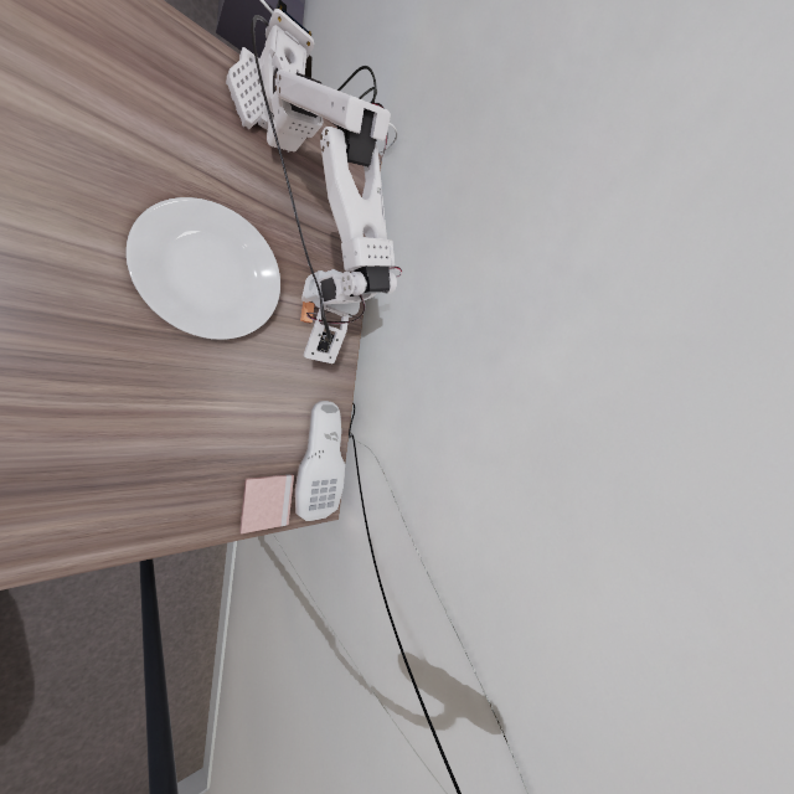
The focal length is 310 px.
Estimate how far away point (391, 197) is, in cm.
56.8
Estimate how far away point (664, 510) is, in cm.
25.4
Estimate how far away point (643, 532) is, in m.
0.263
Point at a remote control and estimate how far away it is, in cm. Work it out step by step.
Location: (312, 475)
Edge pixels: (315, 519), (328, 402)
Size in pixels = sqrt((328 - 315)**2 + (519 - 402)**2) = 118 px
Real size ~ 20.6 cm
Distance from the camera = focal length * real size / size in pixels = 310 * 20.6 / 118 = 54.1 cm
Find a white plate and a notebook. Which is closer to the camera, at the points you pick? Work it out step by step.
White plate: at (179, 247), depth ~ 39.6 cm
Notebook: at (267, 509), depth ~ 50.1 cm
Comparison: 39.6 < 50.1
Closer to the camera: white plate
